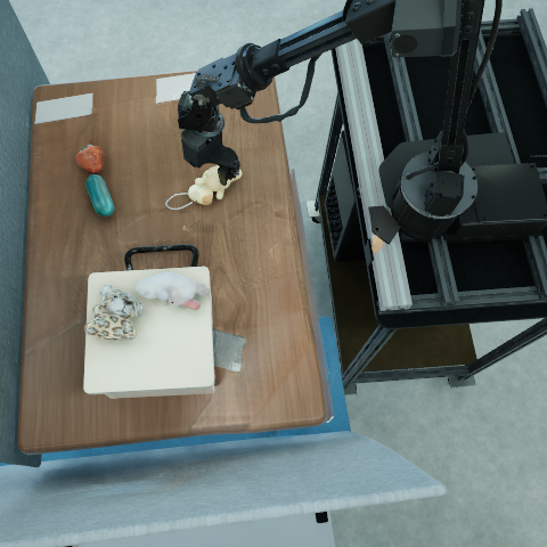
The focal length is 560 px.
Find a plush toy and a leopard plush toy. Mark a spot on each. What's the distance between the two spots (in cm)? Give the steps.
Plush toy: pixel (178, 285), depth ≈ 64.4 cm
Leopard plush toy: pixel (113, 326), depth ≈ 63.0 cm
Offset across the image ≈ 8.5 cm
Depth offset = 64.4 - 63.0 = 1.4 cm
Distance = √(offset across the image² + depth offset²) = √(8.5² + 1.4²) = 8.6 cm
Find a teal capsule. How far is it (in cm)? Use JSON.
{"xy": [100, 205], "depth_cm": 80.6}
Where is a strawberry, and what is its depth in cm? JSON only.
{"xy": [89, 154], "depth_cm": 82.5}
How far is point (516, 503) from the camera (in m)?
1.271
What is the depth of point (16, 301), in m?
0.777
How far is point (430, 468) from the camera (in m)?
1.303
